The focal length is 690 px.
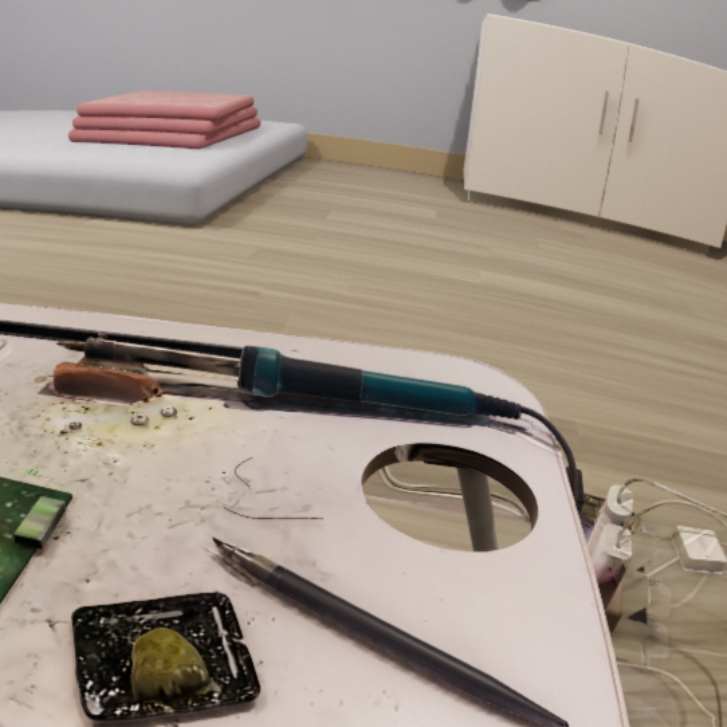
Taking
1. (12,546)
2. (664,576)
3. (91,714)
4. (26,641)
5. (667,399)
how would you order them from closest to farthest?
(91,714), (26,641), (12,546), (664,576), (667,399)

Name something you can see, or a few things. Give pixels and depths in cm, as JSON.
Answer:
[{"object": "soldering iron", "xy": [295, 378], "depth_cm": 36.3}, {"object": "black rosin tray", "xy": [146, 663], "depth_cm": 19.1}, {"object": "black hobby knife", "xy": [349, 613], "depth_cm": 22.9}]

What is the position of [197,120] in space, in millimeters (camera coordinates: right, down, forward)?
(-431, -669, 1769)

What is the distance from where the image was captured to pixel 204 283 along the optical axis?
1.232m

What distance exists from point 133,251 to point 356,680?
1.290 m

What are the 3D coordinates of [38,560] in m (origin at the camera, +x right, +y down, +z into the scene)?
(-0.122, 0.074, 0.234)

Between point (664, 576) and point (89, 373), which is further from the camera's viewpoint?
point (664, 576)

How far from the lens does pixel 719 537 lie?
74.1 cm

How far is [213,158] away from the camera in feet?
5.431

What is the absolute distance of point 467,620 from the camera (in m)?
0.244

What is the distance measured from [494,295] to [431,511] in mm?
756

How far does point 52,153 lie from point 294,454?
5.294 ft

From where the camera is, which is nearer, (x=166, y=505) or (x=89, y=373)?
(x=166, y=505)

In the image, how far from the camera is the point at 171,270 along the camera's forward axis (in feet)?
4.199

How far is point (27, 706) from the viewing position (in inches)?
6.93

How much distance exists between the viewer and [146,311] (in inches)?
42.75

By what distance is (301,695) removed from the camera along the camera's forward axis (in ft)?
0.664

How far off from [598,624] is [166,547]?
0.174 meters
